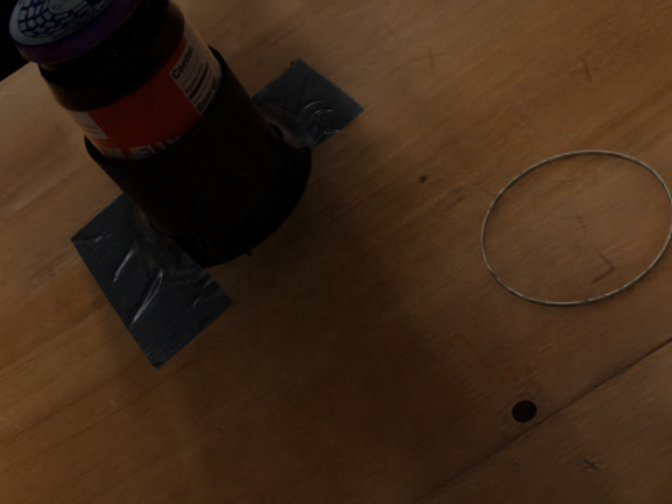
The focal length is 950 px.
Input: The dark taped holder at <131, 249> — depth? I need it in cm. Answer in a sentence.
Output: The distance from the camera to the dark taped holder at <131, 249> is 50.3 centimetres.
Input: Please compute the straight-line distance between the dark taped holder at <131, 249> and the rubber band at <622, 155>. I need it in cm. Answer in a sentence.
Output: From the dark taped holder at <131, 249> to the rubber band at <622, 155> it is 25.4 centimetres.
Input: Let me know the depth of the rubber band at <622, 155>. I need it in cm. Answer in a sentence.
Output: Judging by eye, the rubber band at <622, 155> is 40.5 centimetres from the camera.
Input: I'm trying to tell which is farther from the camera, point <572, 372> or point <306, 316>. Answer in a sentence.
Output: Between point <572, 372> and point <306, 316>, the object deeper in the scene is point <306, 316>.
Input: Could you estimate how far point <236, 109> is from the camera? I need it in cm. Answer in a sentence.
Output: Point <236, 109> is at a depth of 44.8 centimetres.
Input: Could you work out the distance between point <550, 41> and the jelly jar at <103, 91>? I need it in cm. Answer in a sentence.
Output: Measured point to point, point <550, 41> and the jelly jar at <103, 91> are 21.7 centimetres apart.
